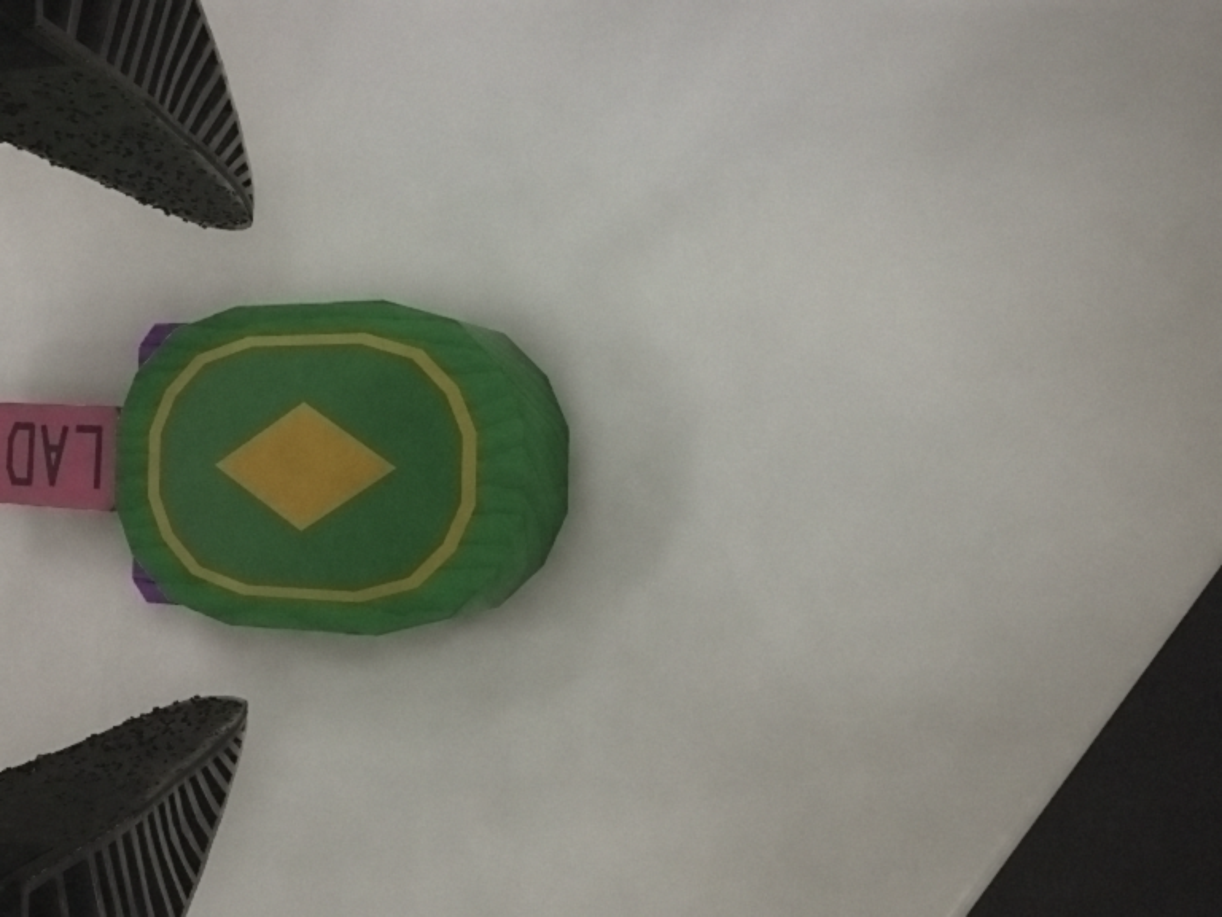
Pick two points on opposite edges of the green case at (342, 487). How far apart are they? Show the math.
Physical size ≈ 6.1 cm
Edges: (342, 301), (342, 633)
Size in the image = 633 - 301 = 332 px
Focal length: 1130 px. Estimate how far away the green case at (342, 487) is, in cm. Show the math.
Depth = focal length · physical size / size in the image = 1130 · 6.1 / 332 = 20.8 cm
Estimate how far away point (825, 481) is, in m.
0.198
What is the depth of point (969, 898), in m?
0.188
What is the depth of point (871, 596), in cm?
19.4
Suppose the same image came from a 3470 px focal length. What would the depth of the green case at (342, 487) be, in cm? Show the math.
Depth = focal length · physical size / size in the image = 3470 · 6.1 / 332 = 63.8 cm
